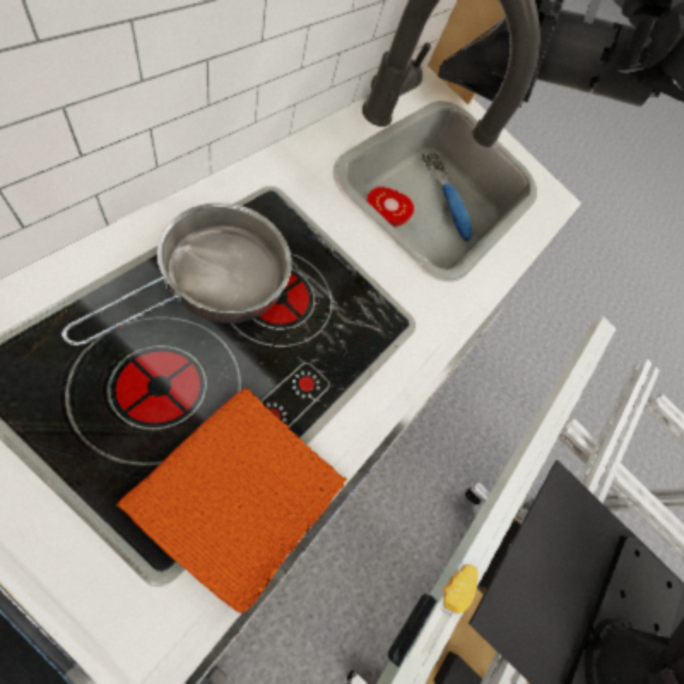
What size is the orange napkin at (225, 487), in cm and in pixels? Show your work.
True size ≈ 10.3 cm
Edges: (179, 445), (293, 549)
Apparent size = √((293 − 179)² + (549 − 445)²) = 154 px
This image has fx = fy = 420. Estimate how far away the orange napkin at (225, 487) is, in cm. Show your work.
Distance = focal length × true size / apparent size = 420 × 10.3 / 154 = 28.1 cm
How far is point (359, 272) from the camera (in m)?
0.397
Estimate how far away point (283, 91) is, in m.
0.376
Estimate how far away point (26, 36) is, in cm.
20.1
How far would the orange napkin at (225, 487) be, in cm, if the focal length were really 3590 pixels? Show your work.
Distance = focal length × true size / apparent size = 3590 × 10.3 / 154 = 240.1 cm
